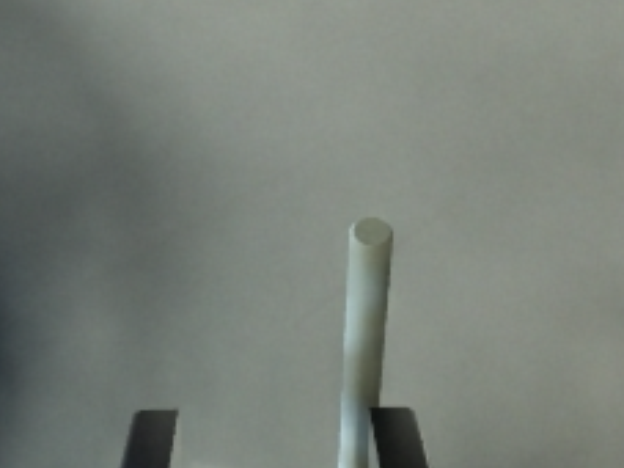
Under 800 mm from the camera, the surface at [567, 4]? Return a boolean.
true
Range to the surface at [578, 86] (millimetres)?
377 mm
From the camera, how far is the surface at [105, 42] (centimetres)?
38.1 cm
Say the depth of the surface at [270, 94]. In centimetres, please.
37.8 cm
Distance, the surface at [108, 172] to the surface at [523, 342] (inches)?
4.6 in
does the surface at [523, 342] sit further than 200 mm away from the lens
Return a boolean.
true
